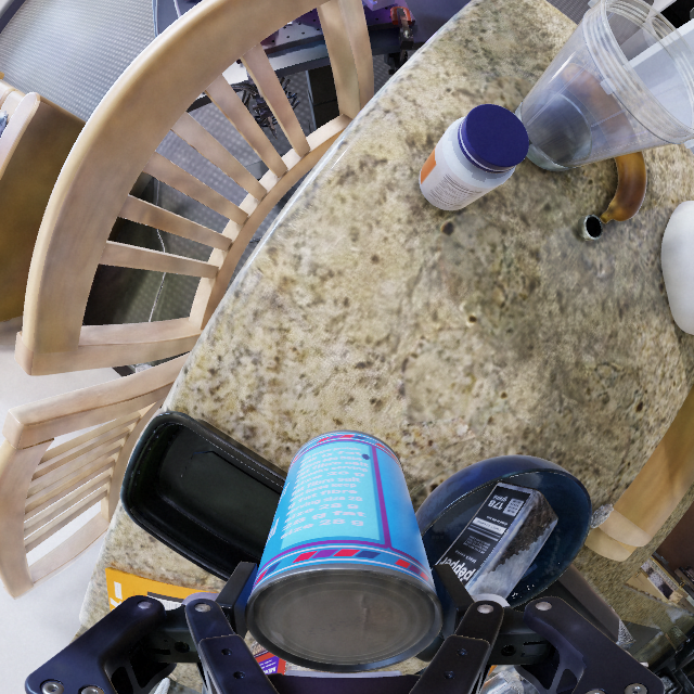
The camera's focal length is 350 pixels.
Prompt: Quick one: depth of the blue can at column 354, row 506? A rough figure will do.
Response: 13 centimetres

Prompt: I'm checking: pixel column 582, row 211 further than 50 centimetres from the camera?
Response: No

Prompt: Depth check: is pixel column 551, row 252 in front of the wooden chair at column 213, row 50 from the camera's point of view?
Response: No

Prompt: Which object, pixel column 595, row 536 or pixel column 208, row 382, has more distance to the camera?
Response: Pixel column 595, row 536

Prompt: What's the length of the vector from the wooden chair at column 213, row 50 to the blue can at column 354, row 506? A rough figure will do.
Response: 33 centimetres

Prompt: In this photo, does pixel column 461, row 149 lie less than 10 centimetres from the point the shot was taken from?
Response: No

